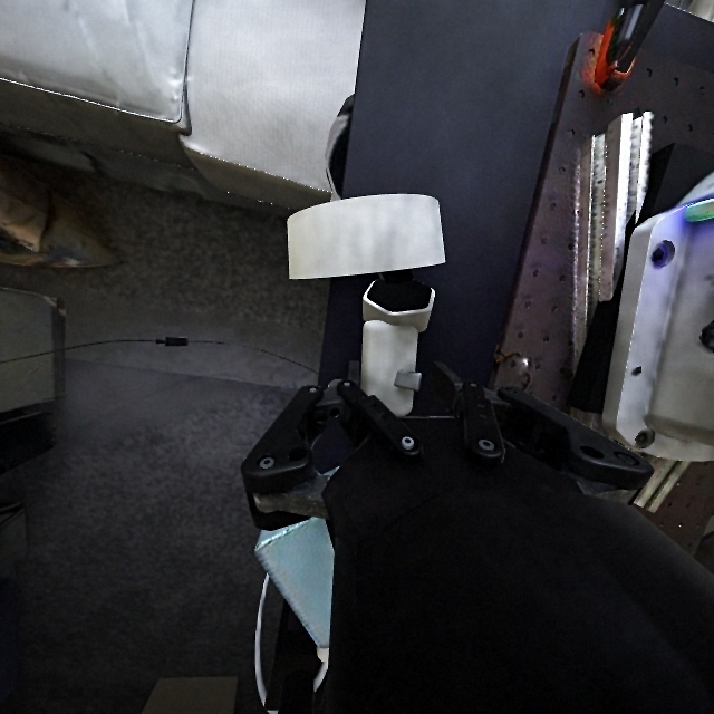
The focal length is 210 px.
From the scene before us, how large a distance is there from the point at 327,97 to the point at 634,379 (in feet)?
2.138

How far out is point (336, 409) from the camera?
0.118 meters

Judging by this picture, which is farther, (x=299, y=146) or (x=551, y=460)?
(x=299, y=146)

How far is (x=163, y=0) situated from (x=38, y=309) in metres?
0.952

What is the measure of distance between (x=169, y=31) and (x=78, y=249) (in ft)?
2.216

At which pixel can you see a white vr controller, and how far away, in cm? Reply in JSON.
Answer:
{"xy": [345, 249], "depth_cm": 9.0}

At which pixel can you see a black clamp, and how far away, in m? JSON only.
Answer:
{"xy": [619, 41], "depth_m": 0.140}

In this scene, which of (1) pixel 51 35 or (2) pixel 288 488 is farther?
(1) pixel 51 35

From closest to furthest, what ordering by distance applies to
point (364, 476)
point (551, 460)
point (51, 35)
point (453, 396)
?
point (364, 476), point (551, 460), point (453, 396), point (51, 35)

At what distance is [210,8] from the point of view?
398 millimetres

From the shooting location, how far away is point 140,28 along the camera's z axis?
1.255 feet

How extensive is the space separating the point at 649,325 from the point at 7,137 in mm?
1346

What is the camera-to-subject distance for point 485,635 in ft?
0.083

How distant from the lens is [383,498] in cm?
6.2

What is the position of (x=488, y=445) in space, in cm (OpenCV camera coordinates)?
(4.5, 3.0, 7.3)

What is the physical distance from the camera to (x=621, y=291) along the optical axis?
0.499ft

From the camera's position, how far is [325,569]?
0.538 feet

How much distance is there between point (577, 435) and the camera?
0.276 ft

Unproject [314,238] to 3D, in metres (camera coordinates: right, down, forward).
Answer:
(-0.019, -0.052, 0.094)
